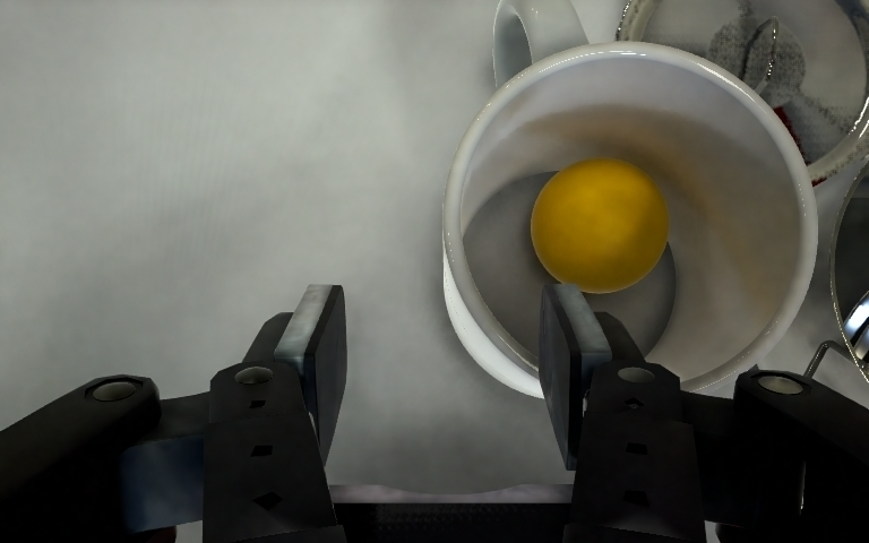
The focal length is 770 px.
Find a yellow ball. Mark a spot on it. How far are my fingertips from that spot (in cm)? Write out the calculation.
Where the fingertips would meet: pixel (443, 323), depth ≈ 15.7 cm
Yellow ball: pixel (596, 220), depth ≈ 21.3 cm
Ahead = object depth - fingertip depth = 21.3 - 15.7 = 5.6 cm
Right of the fingertips ≈ 4.3 cm
Down from the fingertips ≈ -2.5 cm
Straight-line distance = √(ahead² + right² + down²) = √(5.6² + 4.3² + (-2.5)²) = 7.5 cm
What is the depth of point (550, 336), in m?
0.140
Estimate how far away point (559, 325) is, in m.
0.130
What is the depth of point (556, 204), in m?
0.221
